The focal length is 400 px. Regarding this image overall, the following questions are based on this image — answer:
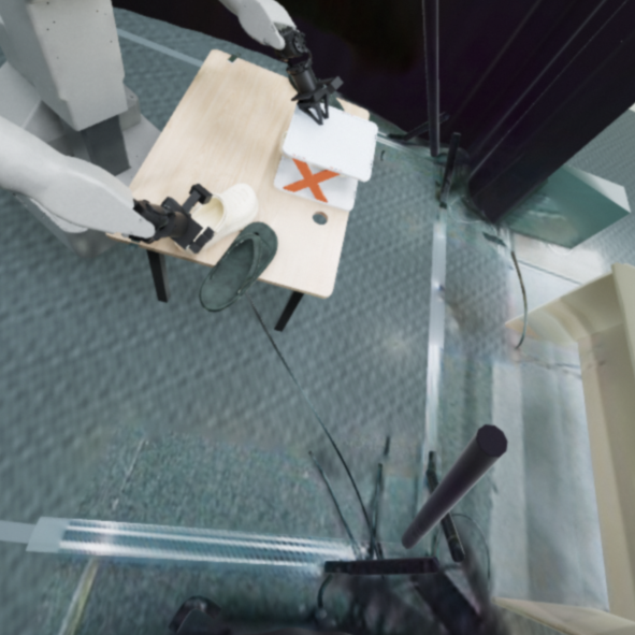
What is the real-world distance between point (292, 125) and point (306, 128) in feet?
0.134

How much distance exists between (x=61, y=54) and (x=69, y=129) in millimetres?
355

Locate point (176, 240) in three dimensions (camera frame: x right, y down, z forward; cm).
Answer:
(-31.6, -20.2, 94.5)

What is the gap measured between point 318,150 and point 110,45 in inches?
23.50

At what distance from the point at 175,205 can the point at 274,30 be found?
0.504 meters

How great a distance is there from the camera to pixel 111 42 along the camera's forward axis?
3.293 ft

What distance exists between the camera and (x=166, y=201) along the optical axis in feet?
3.115

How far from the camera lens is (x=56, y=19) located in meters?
0.873

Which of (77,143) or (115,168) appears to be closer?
(77,143)

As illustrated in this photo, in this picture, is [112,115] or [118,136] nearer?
[112,115]

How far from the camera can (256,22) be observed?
0.926 meters

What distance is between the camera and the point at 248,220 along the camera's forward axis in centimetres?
111.9

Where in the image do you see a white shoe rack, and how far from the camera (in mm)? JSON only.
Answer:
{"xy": [330, 147], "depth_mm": 1085}

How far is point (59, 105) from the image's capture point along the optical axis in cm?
111.8

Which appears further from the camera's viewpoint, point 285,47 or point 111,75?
point 111,75

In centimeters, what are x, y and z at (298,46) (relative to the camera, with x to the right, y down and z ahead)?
(-5.4, -71.0, 92.5)

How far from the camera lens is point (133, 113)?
1.490 m

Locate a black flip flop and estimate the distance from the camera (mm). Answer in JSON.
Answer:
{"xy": [241, 272], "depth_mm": 1074}

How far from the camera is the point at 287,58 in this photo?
37.72 inches
